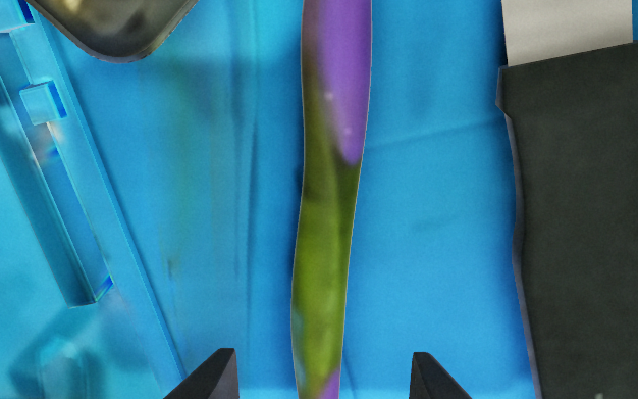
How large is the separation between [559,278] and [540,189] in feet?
0.060

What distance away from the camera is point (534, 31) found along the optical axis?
10.7cm

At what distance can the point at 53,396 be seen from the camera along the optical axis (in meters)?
0.147

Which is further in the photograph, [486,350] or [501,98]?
[486,350]

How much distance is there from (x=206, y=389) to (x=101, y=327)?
5.9cm

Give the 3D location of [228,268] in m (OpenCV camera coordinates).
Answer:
(-0.019, 0.015, 0.133)

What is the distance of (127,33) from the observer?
110 mm

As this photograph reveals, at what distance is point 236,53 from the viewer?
117 mm

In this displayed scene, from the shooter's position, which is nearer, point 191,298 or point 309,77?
point 309,77

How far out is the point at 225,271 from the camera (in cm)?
13.4

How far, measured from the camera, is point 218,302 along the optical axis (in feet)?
0.447

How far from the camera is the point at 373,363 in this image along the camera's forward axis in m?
0.141

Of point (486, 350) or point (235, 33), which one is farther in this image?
point (486, 350)

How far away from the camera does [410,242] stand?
0.426 ft

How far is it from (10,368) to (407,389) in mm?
92

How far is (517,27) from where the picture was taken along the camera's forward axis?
10.7 centimetres

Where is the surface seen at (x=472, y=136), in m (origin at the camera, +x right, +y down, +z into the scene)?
(0.030, -0.012, 0.121)

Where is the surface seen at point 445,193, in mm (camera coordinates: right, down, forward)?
(26, -1, 126)

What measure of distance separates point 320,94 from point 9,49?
59 mm

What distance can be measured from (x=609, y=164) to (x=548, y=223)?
15 millimetres

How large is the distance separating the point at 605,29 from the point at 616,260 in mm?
43
